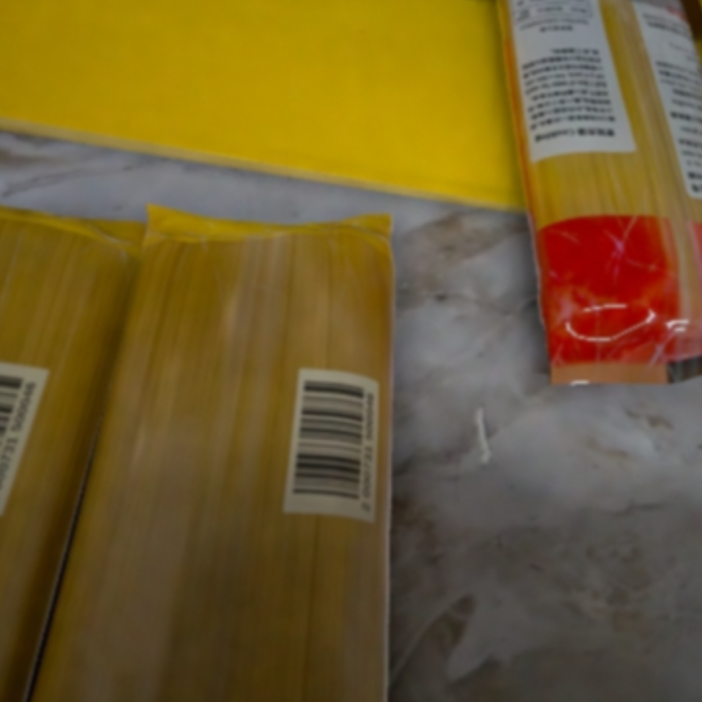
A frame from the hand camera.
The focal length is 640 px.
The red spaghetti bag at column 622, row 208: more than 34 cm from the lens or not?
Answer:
No
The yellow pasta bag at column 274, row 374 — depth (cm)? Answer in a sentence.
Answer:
Looking through the camera, the yellow pasta bag at column 274, row 374 is about 17.0 cm away.
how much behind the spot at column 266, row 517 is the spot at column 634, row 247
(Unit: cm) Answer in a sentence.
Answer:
From the camera, the spot at column 634, row 247 is more distant than the spot at column 266, row 517 by 4.7 cm.
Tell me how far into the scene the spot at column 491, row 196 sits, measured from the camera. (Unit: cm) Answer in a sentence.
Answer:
The distance between the lens and the spot at column 491, row 196 is 23.5 cm.
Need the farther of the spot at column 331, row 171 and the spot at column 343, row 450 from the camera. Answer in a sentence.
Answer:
Comparing the spot at column 343, row 450 and the spot at column 331, row 171, the more distant object is the spot at column 331, row 171.
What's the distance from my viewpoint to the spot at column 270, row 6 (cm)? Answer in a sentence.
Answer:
The depth of the spot at column 270, row 6 is 26.1 cm.
